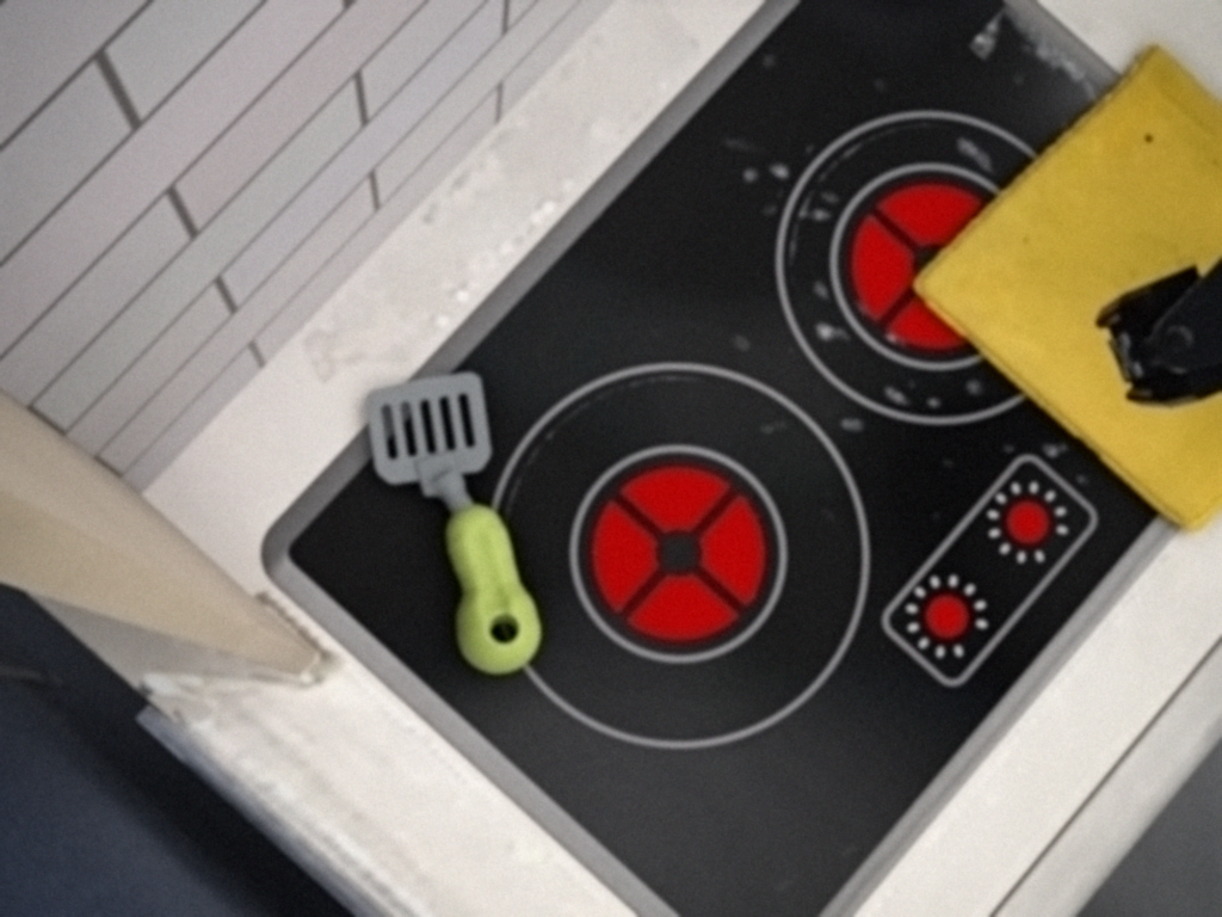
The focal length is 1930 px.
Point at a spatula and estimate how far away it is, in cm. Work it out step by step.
Pixel: (476, 574)
Edges: (417, 379), (487, 670)
Apparent size = √((487 − 417)² + (670 − 379)²) = 299 px
Real size ≈ 8.8 cm
Distance from the camera = focal length × real size ÷ apparent size = 1930 × 8.8 ÷ 299 = 56.8 cm
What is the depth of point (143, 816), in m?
0.577
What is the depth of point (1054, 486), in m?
0.575
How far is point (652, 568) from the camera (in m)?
0.562
